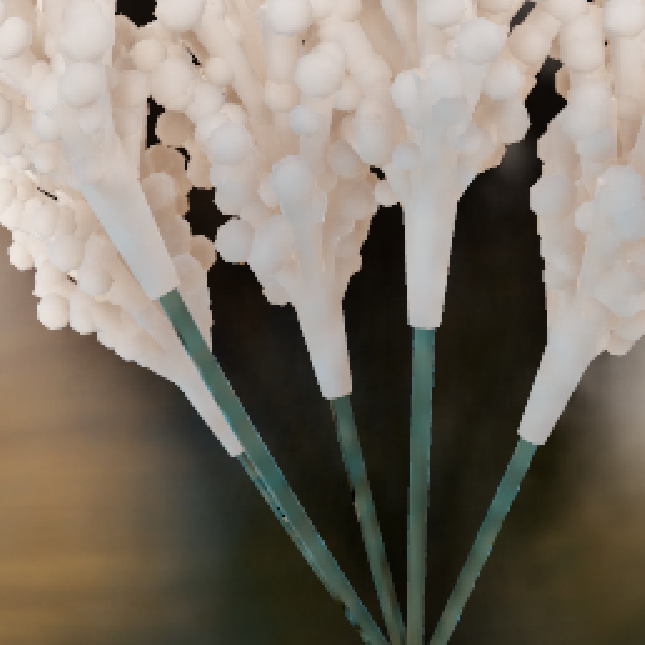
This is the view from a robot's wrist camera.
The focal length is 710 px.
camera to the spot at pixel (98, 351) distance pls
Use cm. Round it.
roughly 9 cm

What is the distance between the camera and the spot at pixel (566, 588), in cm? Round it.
roughly 8 cm

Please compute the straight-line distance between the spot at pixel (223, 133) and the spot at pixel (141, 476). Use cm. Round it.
roughly 5 cm

